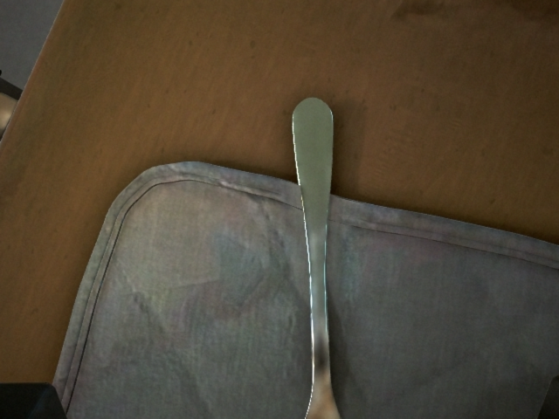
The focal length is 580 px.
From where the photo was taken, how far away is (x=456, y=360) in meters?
0.205

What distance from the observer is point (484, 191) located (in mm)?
221

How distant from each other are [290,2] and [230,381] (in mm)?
149

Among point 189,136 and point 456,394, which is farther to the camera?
point 189,136

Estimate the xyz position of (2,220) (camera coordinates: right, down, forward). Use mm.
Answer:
(-112, 4, 236)

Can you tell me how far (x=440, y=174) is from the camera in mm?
223

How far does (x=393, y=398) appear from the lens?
0.206 metres

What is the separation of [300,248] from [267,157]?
4.0 cm

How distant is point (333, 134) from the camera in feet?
0.749

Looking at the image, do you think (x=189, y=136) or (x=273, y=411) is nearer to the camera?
(x=273, y=411)

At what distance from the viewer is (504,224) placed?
8.63 inches

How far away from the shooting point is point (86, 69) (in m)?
0.240

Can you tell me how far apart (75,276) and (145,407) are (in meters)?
0.058

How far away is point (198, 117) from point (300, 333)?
9.4 cm

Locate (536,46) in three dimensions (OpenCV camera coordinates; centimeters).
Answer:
(9.9, -6.3, 22.5)

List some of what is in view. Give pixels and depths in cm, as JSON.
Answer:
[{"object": "silver utensil", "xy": [305, 126], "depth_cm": 21.9}]

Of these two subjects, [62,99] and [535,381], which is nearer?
[535,381]

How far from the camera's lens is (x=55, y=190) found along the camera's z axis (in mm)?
235
